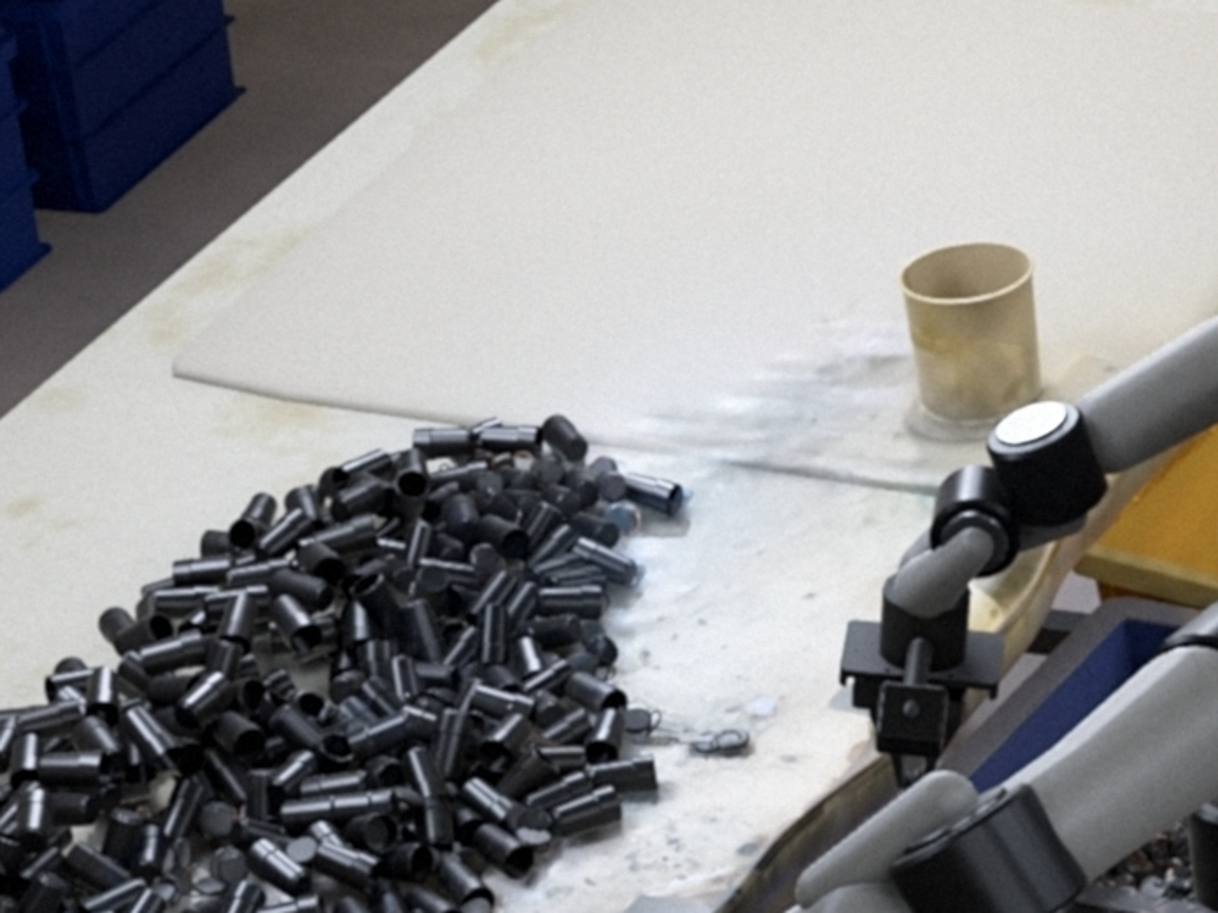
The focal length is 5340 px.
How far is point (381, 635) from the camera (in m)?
3.745
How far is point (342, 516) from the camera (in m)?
3.844
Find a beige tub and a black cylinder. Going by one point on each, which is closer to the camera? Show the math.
Beige tub: at (971, 283), depth ≈ 398.1 cm
Black cylinder: at (81, 754), depth ≈ 354.0 cm
Compare the depths: 354.0 < 398.1
Closer to the camera: black cylinder
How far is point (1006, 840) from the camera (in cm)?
270.6
